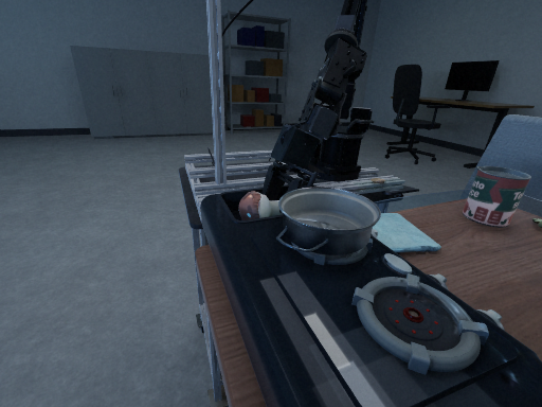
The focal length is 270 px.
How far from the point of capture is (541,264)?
0.35m

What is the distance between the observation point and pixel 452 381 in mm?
156

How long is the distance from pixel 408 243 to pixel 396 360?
227 mm

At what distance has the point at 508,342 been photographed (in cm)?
18.1

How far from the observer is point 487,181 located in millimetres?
421

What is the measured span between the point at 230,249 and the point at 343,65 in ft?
0.91

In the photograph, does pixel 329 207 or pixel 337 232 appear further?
pixel 329 207

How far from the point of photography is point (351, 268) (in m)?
0.25

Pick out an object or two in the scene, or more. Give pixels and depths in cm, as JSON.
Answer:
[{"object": "silver metal pot", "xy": [337, 225], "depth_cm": 29.6}, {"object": "tomato sauce can", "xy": [487, 192], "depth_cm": 42.4}]

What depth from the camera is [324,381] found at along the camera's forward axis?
0.514 ft

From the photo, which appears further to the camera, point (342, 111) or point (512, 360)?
point (342, 111)

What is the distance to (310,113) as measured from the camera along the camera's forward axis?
0.33 metres

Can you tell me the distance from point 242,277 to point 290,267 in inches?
1.73

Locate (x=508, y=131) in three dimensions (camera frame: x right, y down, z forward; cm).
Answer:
(52.6, -15.8, 59.5)

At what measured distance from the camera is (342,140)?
1.846 ft

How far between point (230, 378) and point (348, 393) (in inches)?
3.63

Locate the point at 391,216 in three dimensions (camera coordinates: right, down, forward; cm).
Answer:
(19.4, 2.1, 43.4)

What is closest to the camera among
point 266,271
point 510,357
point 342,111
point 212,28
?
point 510,357
